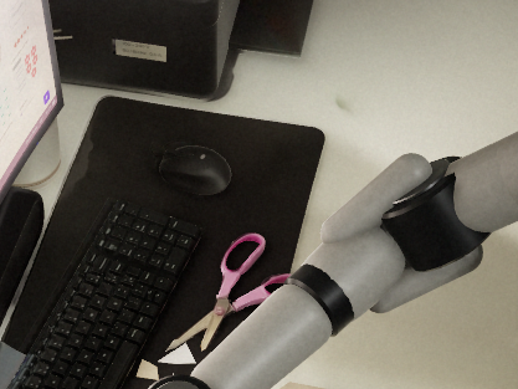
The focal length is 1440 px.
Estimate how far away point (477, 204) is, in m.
1.173
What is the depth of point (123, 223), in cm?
160.9
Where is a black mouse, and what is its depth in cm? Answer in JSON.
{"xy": [191, 177], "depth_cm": 164.4}
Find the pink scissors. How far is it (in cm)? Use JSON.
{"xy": [256, 296], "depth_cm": 156.1}
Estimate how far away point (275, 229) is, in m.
1.629
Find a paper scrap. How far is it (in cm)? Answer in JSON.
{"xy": [175, 357], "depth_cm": 152.7}
